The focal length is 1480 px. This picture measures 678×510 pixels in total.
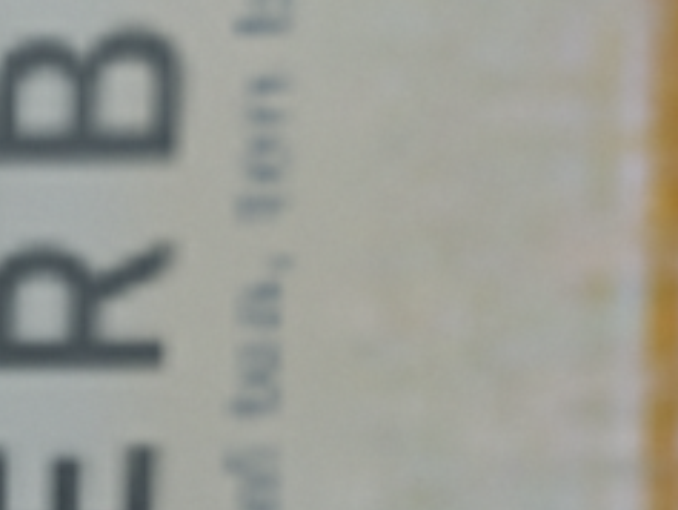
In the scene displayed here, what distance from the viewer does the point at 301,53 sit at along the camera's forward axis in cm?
11.2

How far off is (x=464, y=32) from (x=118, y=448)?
4.1 cm

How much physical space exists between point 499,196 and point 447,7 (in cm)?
1.5

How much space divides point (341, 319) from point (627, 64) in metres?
0.029

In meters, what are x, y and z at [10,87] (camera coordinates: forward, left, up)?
(0.113, 0.025, 0.013)

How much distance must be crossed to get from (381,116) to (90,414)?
32 mm

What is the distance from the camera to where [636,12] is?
0.367 ft

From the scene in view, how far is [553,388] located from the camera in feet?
0.370

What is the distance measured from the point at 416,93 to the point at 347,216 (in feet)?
0.035

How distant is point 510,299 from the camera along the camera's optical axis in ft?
0.369

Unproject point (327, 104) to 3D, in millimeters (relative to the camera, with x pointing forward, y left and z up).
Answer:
(112, 1, 11)

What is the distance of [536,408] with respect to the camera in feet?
0.370

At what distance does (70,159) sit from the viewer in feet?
0.369

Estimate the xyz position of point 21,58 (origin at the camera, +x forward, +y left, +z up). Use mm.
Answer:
(113, 24, 15)

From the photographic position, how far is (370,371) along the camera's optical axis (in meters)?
0.113

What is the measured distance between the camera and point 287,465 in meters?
0.113

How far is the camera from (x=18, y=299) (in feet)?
0.369
